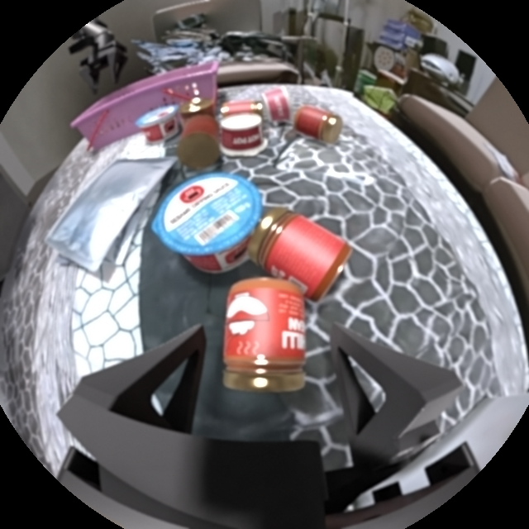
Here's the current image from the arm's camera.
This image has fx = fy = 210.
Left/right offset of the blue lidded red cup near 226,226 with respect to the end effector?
Left by 0.028 metres
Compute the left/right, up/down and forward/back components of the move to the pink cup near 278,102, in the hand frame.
Right by 0.018 metres / up by 0.222 metres / forward by 0.245 metres
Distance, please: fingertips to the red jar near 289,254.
About 0.050 metres
